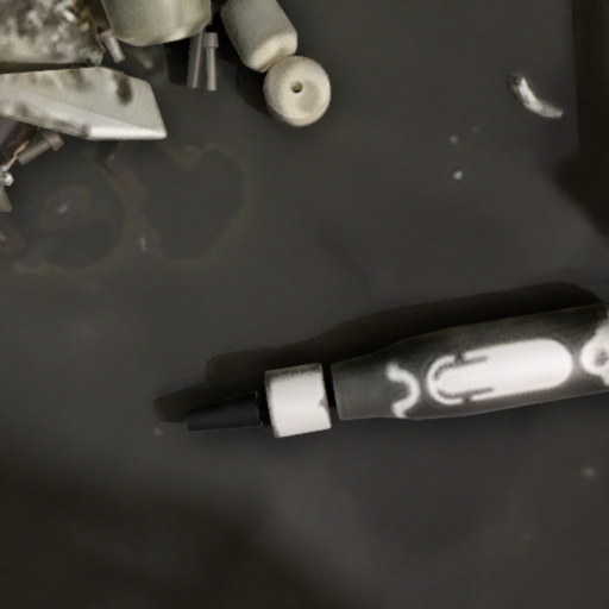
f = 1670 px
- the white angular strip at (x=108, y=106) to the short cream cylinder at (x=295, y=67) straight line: 2.0 inches
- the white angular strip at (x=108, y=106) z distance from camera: 16.8 inches
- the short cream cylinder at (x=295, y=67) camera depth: 17.1 inches
